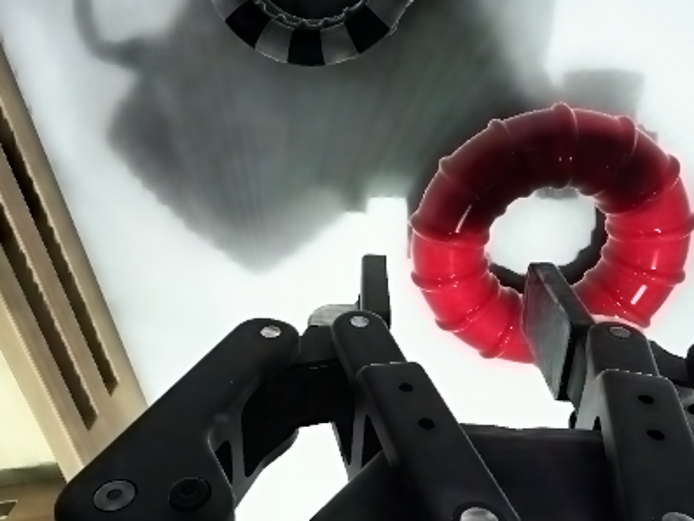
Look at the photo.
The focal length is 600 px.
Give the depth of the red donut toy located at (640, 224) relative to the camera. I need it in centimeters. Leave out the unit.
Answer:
19.4
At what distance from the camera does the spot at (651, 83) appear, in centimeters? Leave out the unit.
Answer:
20.0
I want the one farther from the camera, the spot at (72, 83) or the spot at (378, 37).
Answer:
spot at (72, 83)
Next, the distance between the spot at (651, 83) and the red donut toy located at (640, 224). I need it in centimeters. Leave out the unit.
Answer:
4.8
